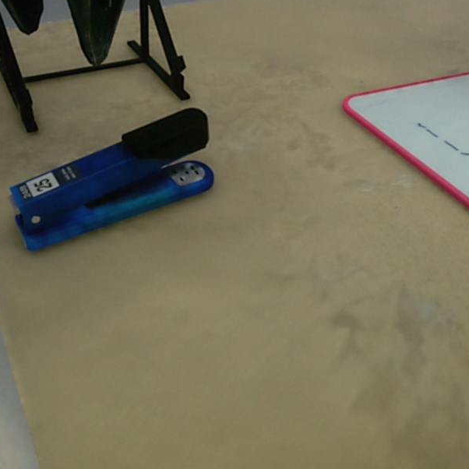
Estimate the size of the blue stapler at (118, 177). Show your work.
Real size ≈ 14.3 cm
Opposite edges: (14, 215), (206, 146)
Size in the image = √((206 − 14)² + (215 − 146)²) = 204 px
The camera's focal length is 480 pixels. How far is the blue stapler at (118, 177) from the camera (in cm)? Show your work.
Distance from the camera = focal length × real size / size in the image = 480 × 14.3 / 204 = 33.6 cm
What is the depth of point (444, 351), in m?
0.27
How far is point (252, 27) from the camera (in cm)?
63.9
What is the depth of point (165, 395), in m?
0.25
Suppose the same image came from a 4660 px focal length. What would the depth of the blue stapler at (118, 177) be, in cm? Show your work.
Distance from the camera = focal length × real size / size in the image = 4660 × 14.3 / 204 = 326.7 cm
